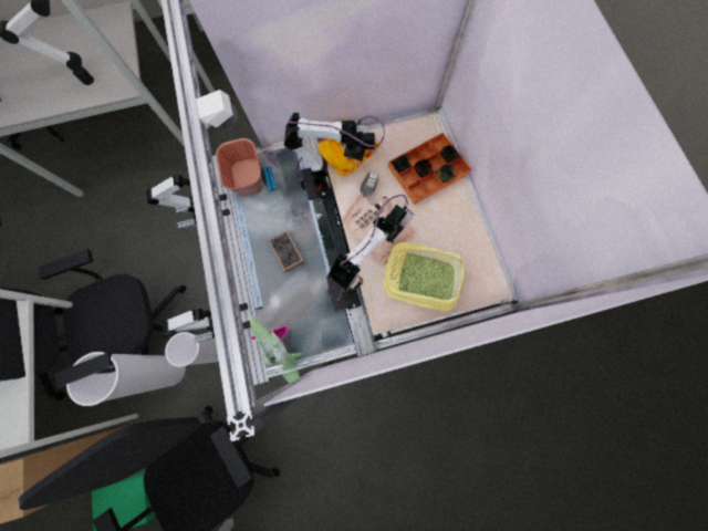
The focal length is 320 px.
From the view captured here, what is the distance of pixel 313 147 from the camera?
1.789 metres

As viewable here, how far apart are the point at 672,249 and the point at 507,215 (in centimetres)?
71.8

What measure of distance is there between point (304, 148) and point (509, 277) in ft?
3.825

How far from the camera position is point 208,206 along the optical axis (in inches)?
24.67

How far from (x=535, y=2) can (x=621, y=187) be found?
645mm

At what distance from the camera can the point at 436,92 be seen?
177.0cm

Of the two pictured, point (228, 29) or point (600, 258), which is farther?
point (228, 29)

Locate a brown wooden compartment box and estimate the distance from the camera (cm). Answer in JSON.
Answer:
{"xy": [431, 149], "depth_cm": 176.4}

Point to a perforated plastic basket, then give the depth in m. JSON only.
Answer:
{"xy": [230, 168], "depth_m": 1.754}

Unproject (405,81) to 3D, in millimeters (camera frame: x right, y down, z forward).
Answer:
(262, -939, 1632)

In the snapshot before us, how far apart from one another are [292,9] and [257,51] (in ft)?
0.701

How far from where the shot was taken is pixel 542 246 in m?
1.285

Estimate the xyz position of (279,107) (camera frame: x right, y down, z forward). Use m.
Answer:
(-0.369, -0.779, 1.581)

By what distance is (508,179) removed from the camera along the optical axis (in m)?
1.397

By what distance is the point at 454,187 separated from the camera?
1720 millimetres

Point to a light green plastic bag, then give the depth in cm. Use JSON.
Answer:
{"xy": [273, 342], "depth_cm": 129.3}

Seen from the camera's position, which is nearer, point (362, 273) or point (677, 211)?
point (677, 211)

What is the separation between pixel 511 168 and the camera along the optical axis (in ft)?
4.436

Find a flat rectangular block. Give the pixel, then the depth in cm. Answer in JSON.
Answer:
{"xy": [279, 243], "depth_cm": 162.3}

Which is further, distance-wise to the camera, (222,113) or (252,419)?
(222,113)

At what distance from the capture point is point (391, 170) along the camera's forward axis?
1.744 metres
